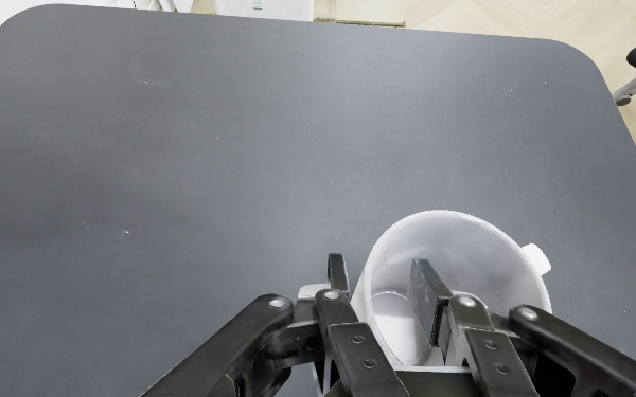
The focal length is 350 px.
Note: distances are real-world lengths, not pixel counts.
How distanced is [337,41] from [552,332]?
38.8cm

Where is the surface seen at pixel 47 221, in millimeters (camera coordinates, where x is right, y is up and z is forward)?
(-225, -19, 293)

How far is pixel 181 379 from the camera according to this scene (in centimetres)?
8.1

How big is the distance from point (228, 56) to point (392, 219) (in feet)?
0.842

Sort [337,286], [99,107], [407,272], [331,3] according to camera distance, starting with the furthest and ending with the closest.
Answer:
[331,3]
[99,107]
[407,272]
[337,286]

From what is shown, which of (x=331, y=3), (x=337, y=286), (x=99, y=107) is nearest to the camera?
(x=337, y=286)

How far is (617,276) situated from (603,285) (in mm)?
17

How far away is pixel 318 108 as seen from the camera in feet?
1.207

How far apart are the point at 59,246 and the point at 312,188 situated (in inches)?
8.33

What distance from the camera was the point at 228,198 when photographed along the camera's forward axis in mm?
313

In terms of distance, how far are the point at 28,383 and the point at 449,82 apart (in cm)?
46.0

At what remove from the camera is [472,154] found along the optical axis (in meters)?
0.352

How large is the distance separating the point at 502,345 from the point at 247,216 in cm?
24.2

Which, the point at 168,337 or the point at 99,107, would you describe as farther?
the point at 99,107

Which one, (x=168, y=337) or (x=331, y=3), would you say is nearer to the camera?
(x=168, y=337)

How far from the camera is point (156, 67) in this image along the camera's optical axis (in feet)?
1.250

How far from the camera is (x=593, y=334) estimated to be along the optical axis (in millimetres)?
277

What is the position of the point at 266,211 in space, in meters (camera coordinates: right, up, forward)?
(-0.045, -0.011, 0.310)

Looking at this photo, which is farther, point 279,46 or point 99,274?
point 279,46

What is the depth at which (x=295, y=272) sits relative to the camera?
0.285m

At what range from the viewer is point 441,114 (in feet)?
1.227

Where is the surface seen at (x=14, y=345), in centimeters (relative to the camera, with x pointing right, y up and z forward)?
(-21.5, -10.4, 24.9)

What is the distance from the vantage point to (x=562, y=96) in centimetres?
39.8
